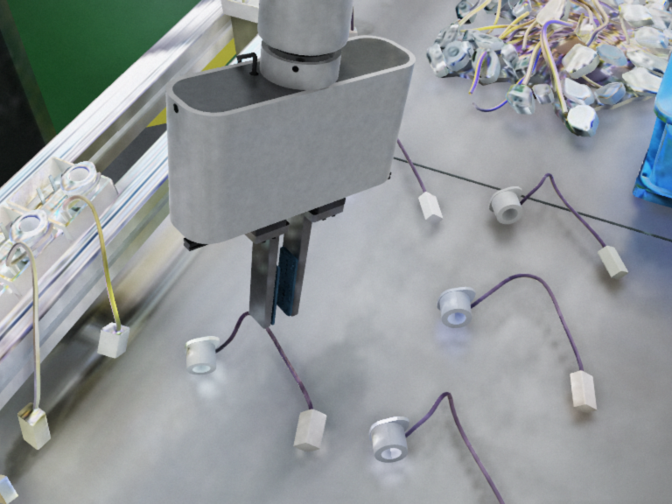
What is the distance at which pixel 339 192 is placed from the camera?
525 mm

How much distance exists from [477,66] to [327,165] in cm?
34.9

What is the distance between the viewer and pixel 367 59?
499 mm

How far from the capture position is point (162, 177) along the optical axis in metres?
0.57

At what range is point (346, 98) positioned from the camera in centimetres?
47.7

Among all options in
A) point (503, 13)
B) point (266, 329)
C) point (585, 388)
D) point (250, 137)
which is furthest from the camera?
point (503, 13)

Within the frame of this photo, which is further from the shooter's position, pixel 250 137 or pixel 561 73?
pixel 561 73

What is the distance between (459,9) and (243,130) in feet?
1.68

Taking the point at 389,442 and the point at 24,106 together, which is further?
the point at 24,106

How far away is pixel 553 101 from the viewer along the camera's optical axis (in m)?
0.77

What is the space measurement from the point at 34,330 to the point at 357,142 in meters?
0.23

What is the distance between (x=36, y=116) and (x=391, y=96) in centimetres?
73.4

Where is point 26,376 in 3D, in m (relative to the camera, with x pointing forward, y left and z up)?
(0.495, 0.189, -0.076)

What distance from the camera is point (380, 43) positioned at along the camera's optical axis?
1.704 feet

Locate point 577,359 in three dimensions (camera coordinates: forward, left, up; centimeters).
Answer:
(58.1, -17.0, -7.5)

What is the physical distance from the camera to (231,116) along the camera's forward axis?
1.400ft

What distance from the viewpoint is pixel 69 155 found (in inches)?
23.13
